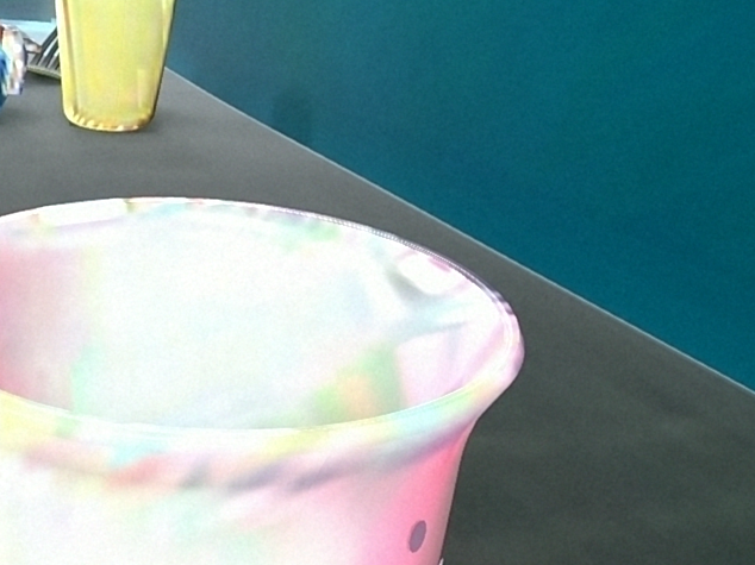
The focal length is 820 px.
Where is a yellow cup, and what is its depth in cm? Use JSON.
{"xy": [108, 32], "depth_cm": 47.6}
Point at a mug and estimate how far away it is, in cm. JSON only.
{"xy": [125, 426], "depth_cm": 6.6}
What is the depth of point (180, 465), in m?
0.07
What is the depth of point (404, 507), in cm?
8.2
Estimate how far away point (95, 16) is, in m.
0.47
